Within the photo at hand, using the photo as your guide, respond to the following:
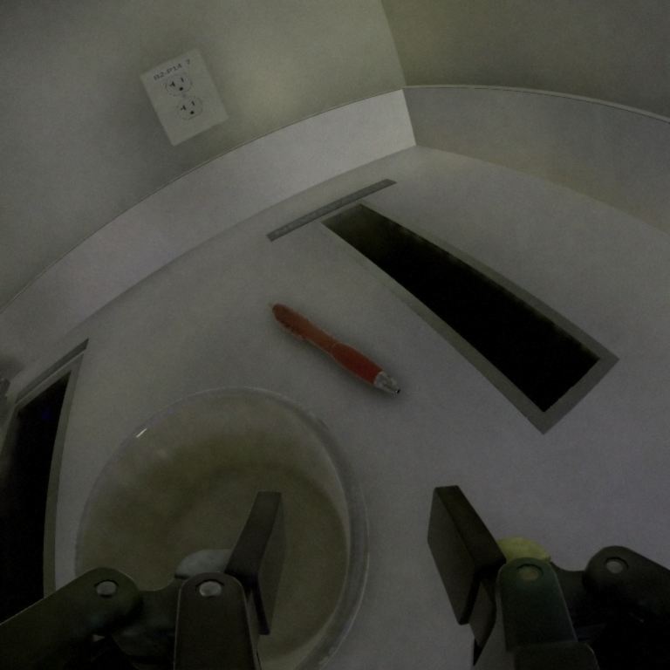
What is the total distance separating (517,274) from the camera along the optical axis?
22.1 cm

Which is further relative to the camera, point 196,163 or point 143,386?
point 196,163

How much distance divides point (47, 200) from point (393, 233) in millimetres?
467

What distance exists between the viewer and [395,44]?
39.8 cm

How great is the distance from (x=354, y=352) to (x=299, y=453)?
7.9 cm

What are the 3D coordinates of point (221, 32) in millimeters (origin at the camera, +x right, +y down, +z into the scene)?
(-150, -399, 310)

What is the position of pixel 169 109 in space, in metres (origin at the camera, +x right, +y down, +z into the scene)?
(-0.217, -0.296, 0.346)

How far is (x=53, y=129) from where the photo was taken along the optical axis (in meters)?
0.28

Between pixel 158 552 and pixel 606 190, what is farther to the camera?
pixel 606 190

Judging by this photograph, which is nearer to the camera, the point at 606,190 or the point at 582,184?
the point at 606,190

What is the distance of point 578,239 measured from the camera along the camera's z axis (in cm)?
22.6

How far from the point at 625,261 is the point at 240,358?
1.016 ft

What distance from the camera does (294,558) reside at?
0.13m

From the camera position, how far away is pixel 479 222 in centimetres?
28.1

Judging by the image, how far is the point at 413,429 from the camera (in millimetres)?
168

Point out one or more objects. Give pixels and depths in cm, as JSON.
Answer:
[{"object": "red pen", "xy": [373, 374], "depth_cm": 18.6}]

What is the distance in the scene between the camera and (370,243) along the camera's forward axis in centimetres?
41.4

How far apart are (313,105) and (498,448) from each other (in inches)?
19.32
